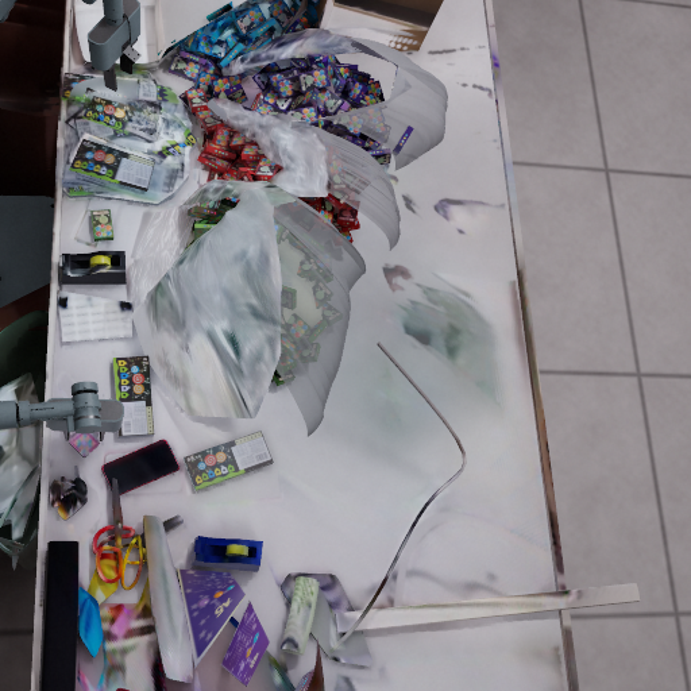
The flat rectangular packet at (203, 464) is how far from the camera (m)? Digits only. 2.36
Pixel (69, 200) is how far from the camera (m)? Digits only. 2.54
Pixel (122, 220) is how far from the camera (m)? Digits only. 2.55
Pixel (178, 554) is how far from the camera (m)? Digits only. 2.30
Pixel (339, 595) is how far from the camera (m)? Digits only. 2.33
